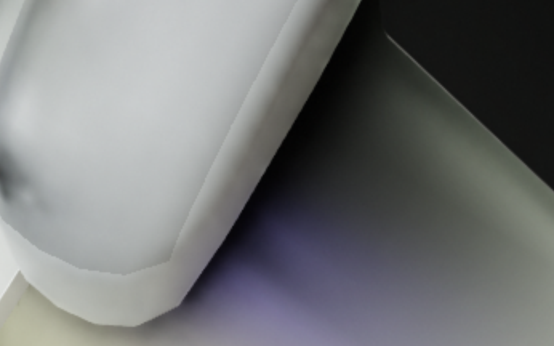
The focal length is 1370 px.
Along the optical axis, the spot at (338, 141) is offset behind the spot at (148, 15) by 10.2 centimeters.
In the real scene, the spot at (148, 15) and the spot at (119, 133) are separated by 4.3 centimeters, point to point.
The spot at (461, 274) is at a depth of 53.0 centimeters.
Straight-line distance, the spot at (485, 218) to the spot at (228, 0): 14.3 centimeters.
